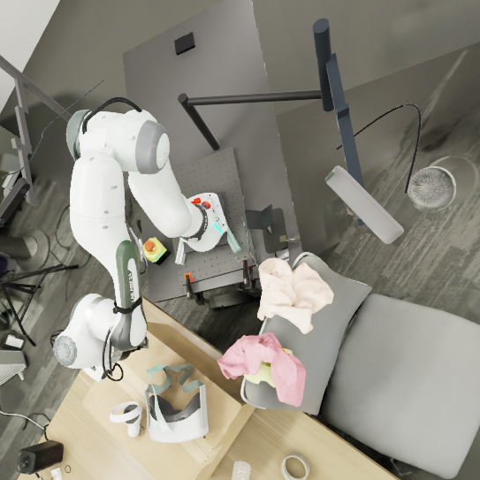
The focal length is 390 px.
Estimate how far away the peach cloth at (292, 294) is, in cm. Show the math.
True size: about 16.6 cm
Endpoints: (260, 284), (325, 304)
Size in pixels = sqrt((325 - 260)^2 + (304 - 284)^2) = 68 px
Depth = focal length * true size / size in pixels = 390 * 16.6 / 68 = 95.2 cm
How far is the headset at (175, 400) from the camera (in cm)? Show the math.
True size: about 22.1 cm
Endpoints: (173, 366), (179, 441)
Size in pixels = sqrt((179 - 173)^2 + (441 - 366)^2) = 75 px
Depth = focal length * true size / size in pixels = 390 * 22.1 / 75 = 114.9 cm
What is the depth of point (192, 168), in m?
1.513
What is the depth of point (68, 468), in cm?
162.7
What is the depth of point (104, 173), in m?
0.725
